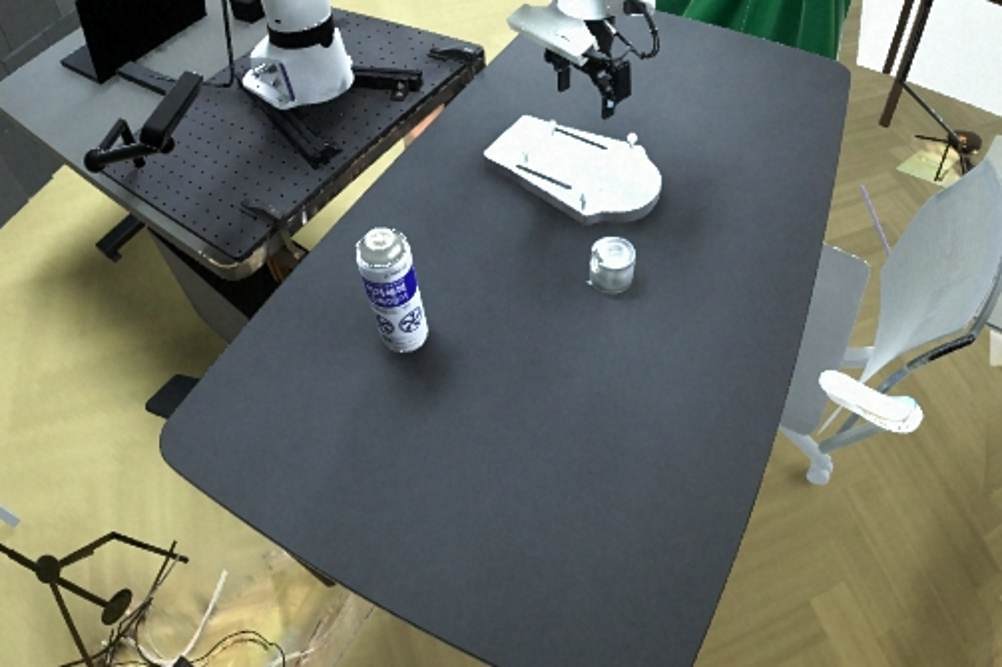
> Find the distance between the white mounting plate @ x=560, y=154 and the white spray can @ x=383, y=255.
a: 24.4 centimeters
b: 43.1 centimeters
b
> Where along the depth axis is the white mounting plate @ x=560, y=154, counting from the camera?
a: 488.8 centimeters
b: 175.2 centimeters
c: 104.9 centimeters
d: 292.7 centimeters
c
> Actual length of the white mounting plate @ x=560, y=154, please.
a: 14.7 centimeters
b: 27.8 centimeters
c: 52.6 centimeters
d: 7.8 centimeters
b
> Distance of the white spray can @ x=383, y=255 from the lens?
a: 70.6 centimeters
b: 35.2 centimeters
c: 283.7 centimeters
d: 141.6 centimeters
a
